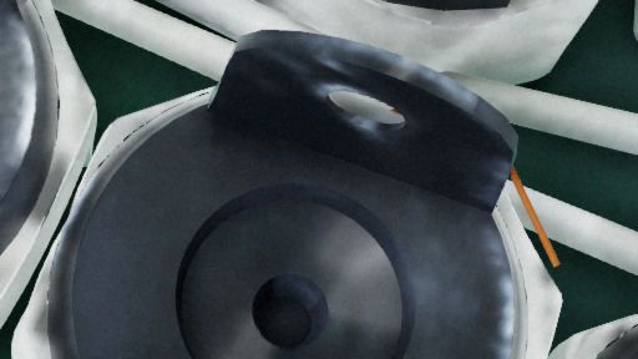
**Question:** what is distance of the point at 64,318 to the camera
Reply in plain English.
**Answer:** 21.7 inches, roughly.

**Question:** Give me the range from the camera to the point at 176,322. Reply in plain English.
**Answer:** Approximately 21.6 inches.

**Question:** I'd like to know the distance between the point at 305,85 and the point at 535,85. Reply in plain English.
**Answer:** Looks like 5.5 inches.

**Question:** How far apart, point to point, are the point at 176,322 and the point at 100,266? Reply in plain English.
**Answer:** Around 0.9 inches.

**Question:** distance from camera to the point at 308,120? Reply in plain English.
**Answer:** Around 21.6 inches.

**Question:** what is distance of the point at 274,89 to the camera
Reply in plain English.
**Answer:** Maybe 21.1 inches.

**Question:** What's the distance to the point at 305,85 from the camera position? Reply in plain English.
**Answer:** Around 20.8 inches.

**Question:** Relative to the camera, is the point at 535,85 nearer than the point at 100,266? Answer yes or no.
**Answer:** no

